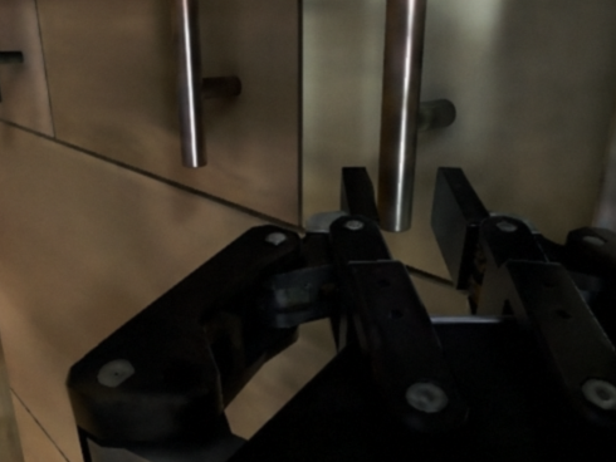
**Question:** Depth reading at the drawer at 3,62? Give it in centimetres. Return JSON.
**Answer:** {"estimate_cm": 45.1}

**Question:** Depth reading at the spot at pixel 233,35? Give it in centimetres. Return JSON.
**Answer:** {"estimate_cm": 26.0}

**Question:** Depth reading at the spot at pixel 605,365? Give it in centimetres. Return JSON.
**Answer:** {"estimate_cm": 8.1}

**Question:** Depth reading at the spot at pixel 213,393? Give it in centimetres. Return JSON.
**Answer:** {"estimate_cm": 8.4}

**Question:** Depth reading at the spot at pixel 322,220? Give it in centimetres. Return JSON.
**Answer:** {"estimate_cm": 14.1}

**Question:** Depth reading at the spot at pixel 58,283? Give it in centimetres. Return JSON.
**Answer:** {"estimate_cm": 53.6}

